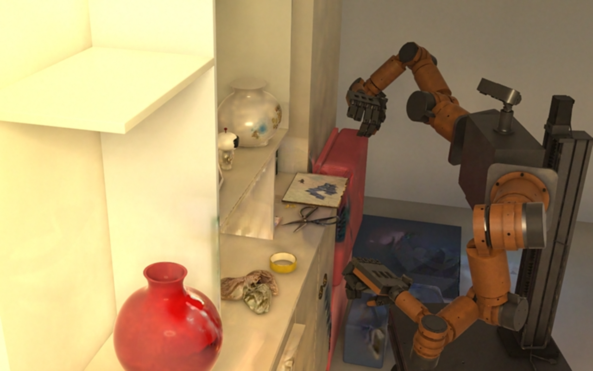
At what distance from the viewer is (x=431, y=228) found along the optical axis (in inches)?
170.19

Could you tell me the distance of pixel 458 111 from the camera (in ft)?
8.51

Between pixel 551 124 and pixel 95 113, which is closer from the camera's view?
pixel 95 113

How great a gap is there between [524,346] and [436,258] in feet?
4.77

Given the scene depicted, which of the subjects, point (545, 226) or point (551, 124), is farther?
point (551, 124)

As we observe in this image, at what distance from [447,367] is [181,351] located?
4.660ft

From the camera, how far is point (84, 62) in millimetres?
1364

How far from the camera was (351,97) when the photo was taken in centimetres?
277.5

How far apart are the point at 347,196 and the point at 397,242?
1480 mm

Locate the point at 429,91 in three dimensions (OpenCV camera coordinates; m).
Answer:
(0.543, -0.384, 2.822)

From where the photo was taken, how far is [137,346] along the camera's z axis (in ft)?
4.45

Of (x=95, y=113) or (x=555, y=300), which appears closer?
(x=95, y=113)

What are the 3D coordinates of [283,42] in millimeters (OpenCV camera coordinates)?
(-39, -438, 2121)

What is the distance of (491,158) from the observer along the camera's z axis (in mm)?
2161

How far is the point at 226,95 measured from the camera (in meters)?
2.23

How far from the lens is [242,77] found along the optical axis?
2.19 meters

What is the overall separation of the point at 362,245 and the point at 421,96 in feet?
5.16
